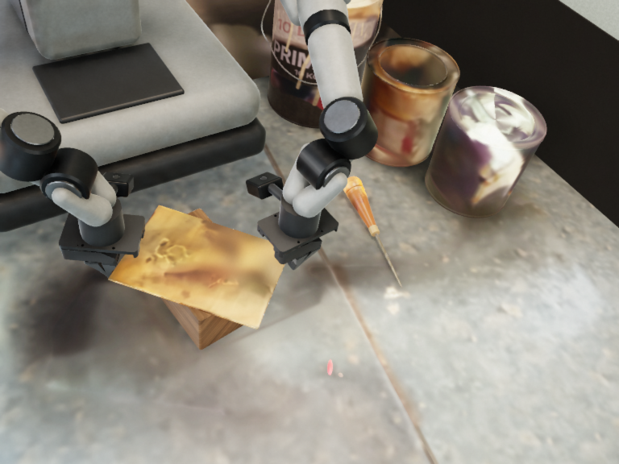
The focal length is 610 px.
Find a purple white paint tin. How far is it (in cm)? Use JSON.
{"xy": [475, 151], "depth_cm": 105.1}
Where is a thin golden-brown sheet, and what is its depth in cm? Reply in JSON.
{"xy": [182, 254], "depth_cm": 91.6}
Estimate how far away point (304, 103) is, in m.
1.238
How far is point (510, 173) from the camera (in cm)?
108.1
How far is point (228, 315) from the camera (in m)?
0.856
